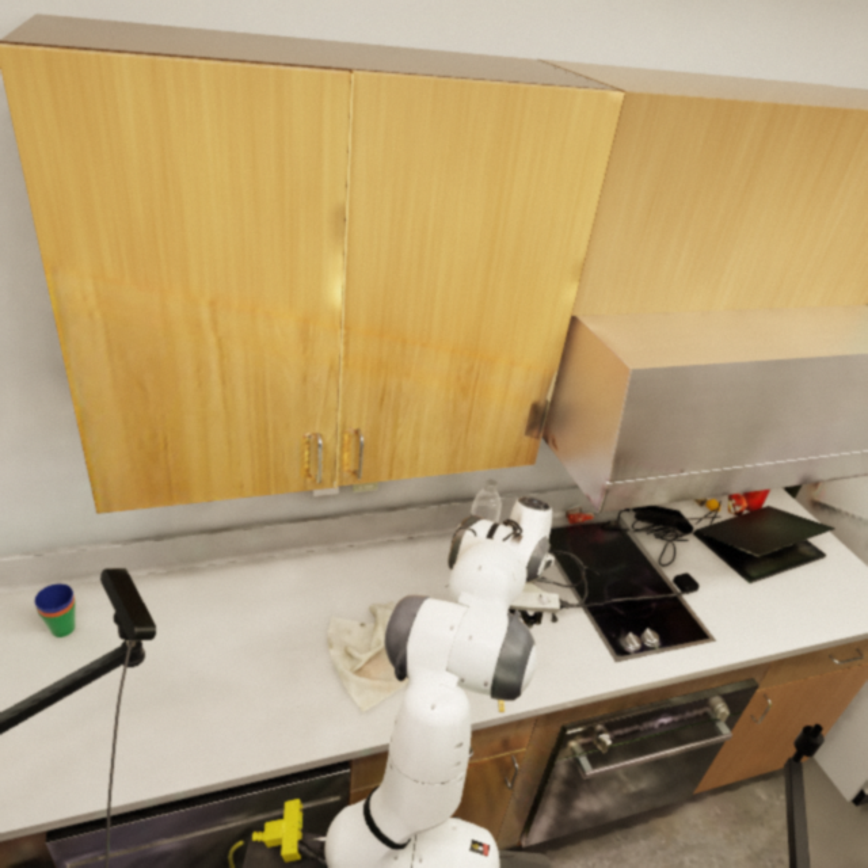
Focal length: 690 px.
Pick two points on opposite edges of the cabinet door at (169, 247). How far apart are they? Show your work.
Physical size: about 75.7 cm
Edges: (159, 507), (177, 57)
Apparent size = sqrt((177 - 159)^2 + (507 - 57)^2) = 450 px
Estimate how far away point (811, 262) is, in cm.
145.6
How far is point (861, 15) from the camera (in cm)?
154.6
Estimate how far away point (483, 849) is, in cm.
99.0
